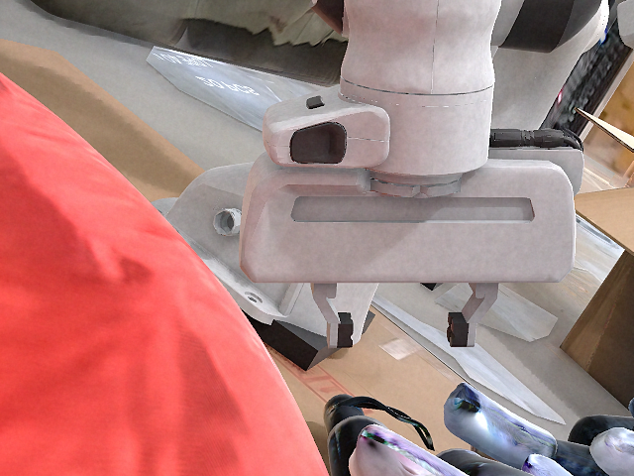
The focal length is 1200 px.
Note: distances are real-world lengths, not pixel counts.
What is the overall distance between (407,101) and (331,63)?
5.025ft

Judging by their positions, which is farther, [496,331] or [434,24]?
[496,331]

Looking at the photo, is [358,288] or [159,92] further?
[159,92]

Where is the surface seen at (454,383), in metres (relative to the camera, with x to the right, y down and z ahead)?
(0.133, 0.141, 1.164)

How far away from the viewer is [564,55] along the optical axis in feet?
4.408

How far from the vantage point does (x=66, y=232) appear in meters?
0.332

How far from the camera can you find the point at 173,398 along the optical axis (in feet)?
0.981

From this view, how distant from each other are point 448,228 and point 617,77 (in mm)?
1780

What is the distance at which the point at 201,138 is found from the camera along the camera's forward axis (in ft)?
4.910

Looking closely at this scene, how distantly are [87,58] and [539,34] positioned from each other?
0.928 metres

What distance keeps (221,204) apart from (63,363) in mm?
766

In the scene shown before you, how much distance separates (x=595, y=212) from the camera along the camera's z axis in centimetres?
131.5

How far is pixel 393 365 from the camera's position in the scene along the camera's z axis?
1120 mm

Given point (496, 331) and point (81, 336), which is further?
point (496, 331)

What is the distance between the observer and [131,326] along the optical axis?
0.313m

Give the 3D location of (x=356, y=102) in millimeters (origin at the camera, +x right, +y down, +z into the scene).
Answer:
(22, -75, 666)

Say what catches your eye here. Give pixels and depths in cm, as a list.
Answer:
- flat sheet (528, 324): 151.4 cm
- strapped covered umbrella (339, 421): 85.9 cm
- white sheet (501, 380): 125.8 cm

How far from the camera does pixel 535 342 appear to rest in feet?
4.819
